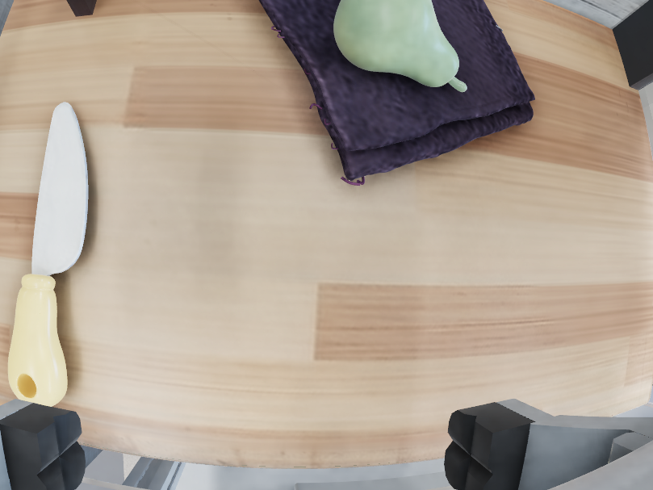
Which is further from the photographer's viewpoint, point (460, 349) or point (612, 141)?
point (612, 141)

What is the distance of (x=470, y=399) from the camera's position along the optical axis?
158 mm

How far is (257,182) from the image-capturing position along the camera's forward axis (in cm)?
15.0

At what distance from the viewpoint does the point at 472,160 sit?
16.6 centimetres

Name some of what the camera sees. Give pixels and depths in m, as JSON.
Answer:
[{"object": "pear", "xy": [371, 31], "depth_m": 0.114}, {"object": "toy knife", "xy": [56, 220], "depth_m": 0.128}]

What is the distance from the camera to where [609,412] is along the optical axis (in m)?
0.17

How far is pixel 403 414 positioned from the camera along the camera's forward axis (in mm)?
153

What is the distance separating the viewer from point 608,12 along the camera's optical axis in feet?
0.59

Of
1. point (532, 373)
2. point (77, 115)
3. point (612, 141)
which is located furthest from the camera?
point (612, 141)

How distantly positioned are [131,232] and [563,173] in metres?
0.20

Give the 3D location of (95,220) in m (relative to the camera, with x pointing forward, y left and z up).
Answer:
(0.138, 0.092, 0.009)

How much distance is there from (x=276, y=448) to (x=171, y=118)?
14.2 cm

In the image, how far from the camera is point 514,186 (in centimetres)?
16.9

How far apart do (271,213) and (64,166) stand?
0.09 metres

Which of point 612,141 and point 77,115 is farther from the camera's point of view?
point 612,141

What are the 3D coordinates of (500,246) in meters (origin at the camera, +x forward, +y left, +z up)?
(0.165, -0.078, -0.002)

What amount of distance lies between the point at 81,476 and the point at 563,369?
200 mm

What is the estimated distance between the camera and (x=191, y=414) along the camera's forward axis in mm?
139
